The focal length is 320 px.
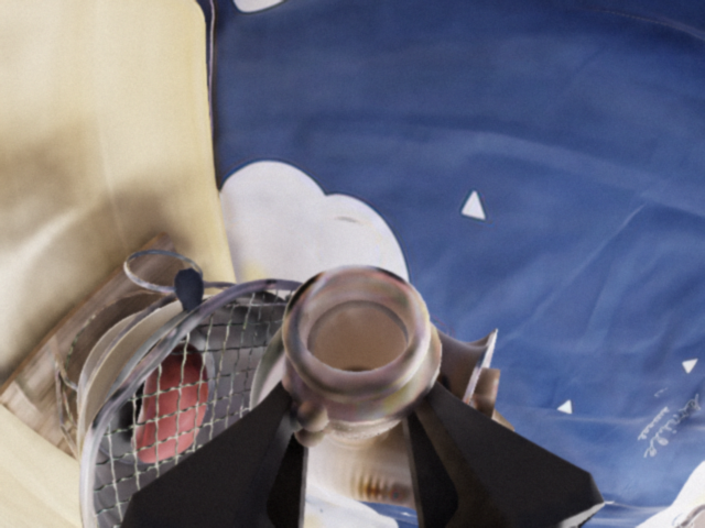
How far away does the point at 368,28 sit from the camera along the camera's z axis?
8.75 inches

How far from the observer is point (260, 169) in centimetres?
30.9

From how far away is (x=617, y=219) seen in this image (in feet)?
0.688

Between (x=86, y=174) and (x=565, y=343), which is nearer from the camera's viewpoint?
(x=86, y=174)

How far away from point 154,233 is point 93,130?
11.9cm

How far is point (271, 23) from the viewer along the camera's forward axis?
259mm

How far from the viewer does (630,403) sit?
10.37 inches

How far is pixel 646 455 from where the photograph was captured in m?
0.273

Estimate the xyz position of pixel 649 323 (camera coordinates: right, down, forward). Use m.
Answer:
(0.305, 0.062, 0.223)

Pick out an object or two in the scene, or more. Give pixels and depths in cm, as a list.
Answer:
- small black grill stove (106,360): 13.0 cm
- wooden board (32,396): 14.1 cm
- round wire grill (177,330): 11.9 cm

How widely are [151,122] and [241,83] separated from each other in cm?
10.4

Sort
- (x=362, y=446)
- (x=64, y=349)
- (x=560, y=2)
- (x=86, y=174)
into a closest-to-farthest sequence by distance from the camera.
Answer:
(x=362, y=446), (x=560, y=2), (x=64, y=349), (x=86, y=174)

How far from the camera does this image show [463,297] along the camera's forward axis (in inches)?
11.71

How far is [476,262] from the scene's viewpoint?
0.279 metres

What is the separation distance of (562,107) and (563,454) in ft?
1.430

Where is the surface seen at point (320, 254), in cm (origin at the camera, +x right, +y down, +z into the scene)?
(-3.5, -1.0, 34.0)

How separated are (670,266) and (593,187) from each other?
0.124 metres

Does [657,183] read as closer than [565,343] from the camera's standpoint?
Yes
